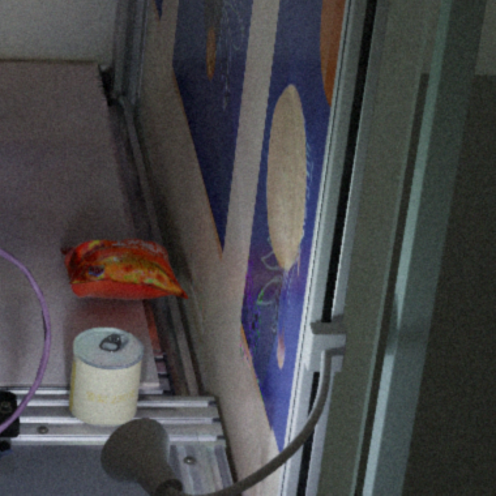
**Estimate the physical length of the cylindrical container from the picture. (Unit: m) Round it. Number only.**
0.1

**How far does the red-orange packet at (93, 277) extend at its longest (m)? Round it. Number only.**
0.1

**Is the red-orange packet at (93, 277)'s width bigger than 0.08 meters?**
No.

